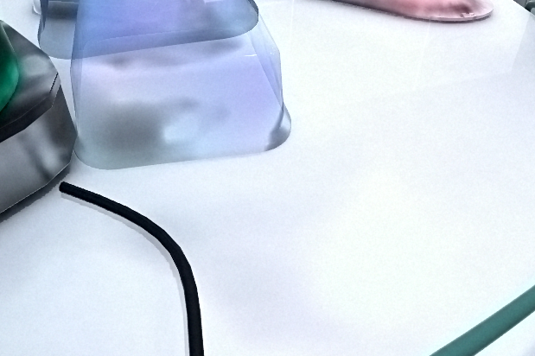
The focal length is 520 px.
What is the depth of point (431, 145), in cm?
29.4
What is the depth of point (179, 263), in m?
0.217
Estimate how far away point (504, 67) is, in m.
0.366
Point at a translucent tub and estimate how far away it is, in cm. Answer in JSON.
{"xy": [234, 98], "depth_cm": 26.1}
